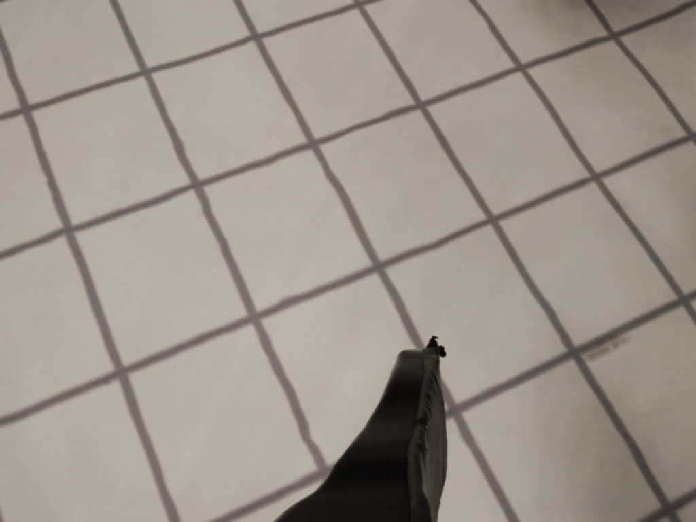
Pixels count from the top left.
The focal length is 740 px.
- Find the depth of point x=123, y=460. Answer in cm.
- 19.2 centimeters
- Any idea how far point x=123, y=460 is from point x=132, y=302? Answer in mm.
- 44 millimeters
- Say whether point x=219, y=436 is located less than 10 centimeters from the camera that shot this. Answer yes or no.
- no
